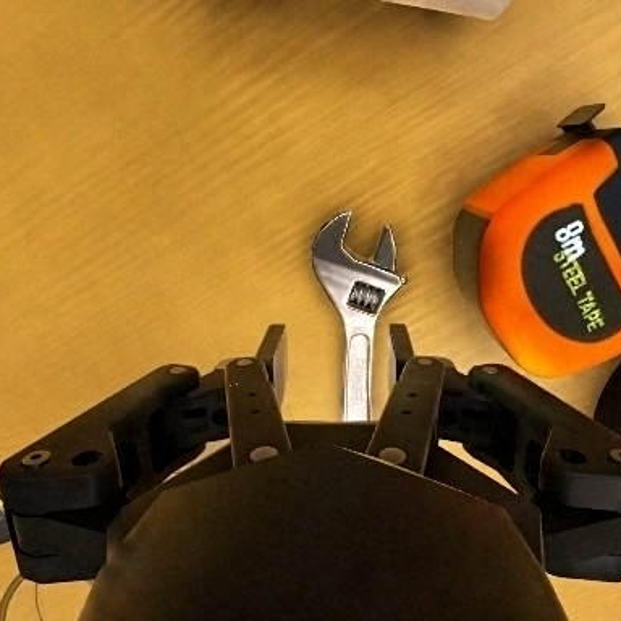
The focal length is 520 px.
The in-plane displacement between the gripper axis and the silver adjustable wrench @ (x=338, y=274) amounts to 0 mm right and 23 mm up.
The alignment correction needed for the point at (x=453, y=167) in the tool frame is 50 mm right and 68 mm up.
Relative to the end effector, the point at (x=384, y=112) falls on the right.
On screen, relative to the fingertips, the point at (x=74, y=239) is higher.
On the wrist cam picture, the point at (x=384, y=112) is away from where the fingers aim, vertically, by 90 mm up.
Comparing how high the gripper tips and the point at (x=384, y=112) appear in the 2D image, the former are lower.
